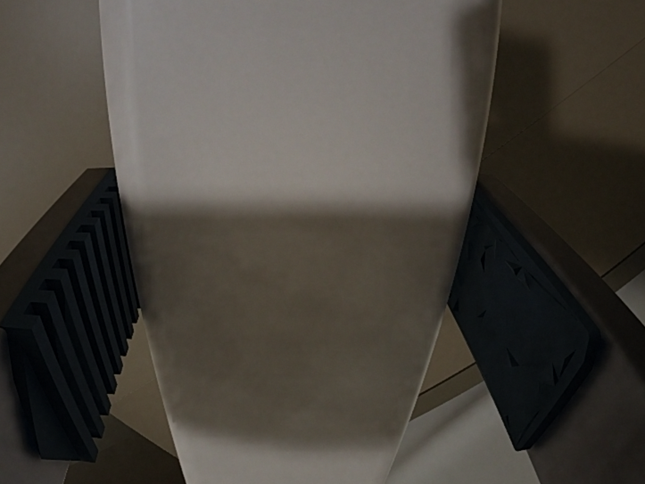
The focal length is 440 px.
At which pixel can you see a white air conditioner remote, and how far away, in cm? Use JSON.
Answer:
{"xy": [293, 176], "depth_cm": 5.6}

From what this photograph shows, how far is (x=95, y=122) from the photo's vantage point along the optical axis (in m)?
0.144

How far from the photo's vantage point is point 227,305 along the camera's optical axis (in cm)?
6.6

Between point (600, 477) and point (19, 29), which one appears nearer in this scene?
point (600, 477)

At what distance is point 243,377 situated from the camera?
0.244 feet

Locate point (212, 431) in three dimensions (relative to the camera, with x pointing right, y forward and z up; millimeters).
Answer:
(-22, 82, -39)

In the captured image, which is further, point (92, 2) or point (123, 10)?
point (92, 2)

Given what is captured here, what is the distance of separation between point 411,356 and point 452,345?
0.150 metres

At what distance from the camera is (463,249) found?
2.90 inches

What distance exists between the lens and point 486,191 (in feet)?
0.230

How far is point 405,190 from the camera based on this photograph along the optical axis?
0.059 metres

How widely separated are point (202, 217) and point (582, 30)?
0.551ft

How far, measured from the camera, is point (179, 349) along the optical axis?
70 mm

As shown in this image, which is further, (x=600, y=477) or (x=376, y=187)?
(x=376, y=187)

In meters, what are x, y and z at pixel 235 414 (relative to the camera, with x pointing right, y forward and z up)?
(-0.016, 0.080, -0.034)

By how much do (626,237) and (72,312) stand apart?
0.239 meters

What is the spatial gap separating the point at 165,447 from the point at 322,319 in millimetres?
226

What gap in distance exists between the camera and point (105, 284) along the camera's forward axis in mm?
56
